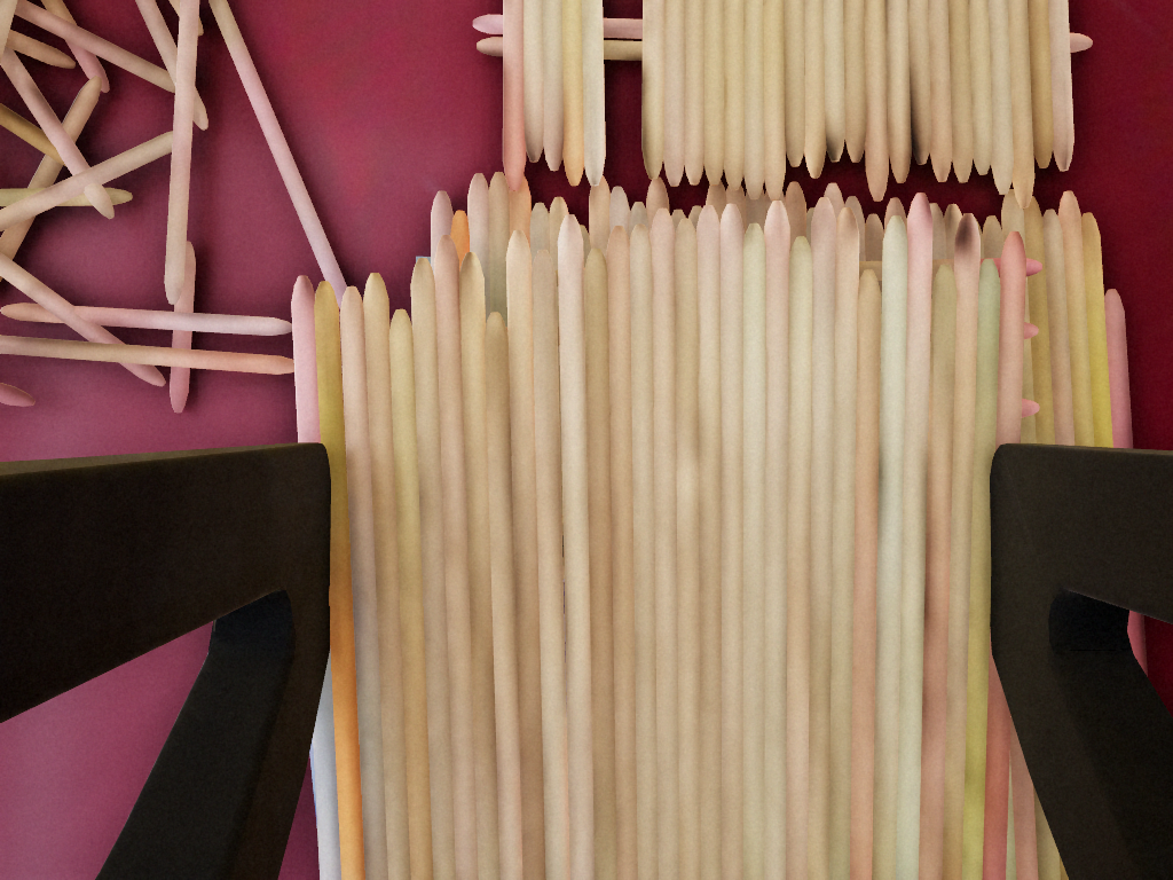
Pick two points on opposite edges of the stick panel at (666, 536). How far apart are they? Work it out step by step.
True size ≈ 5.4 cm
Edge pixels: (331, 536), (990, 536)
Apparent size = 990 - 331 = 659 px
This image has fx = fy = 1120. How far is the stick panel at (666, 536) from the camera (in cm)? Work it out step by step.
Depth = focal length · true size / apparent size = 1120 · 5.4 / 659 = 9.2 cm
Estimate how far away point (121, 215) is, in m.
0.107
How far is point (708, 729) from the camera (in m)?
0.091
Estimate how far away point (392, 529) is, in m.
0.092
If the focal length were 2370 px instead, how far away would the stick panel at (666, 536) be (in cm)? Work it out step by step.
Depth = focal length · true size / apparent size = 2370 · 5.4 / 659 = 19.4 cm
